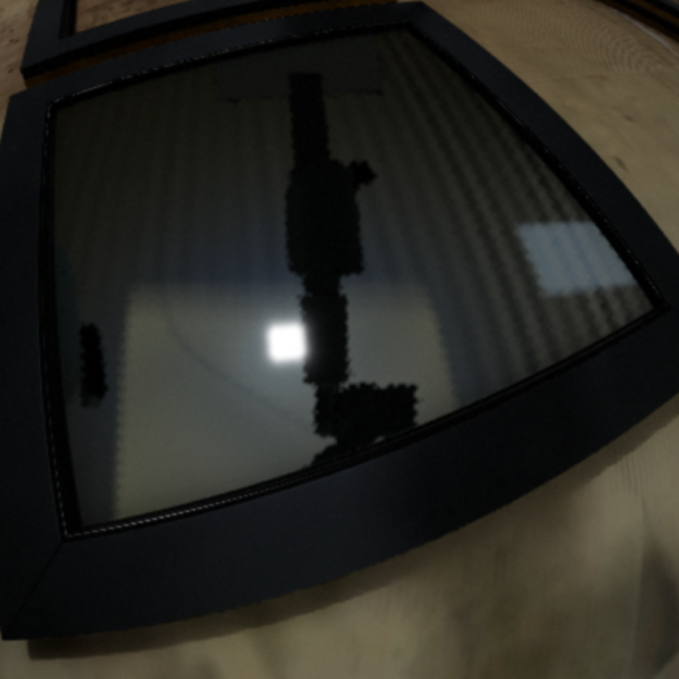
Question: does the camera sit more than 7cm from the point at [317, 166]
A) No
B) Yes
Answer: B) Yes

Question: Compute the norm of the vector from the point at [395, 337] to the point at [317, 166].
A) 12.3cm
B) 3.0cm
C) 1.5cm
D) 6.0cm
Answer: D) 6.0cm

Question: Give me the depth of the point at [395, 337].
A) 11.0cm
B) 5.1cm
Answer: A) 11.0cm

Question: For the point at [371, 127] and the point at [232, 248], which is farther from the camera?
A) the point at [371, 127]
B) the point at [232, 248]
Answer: A) the point at [371, 127]

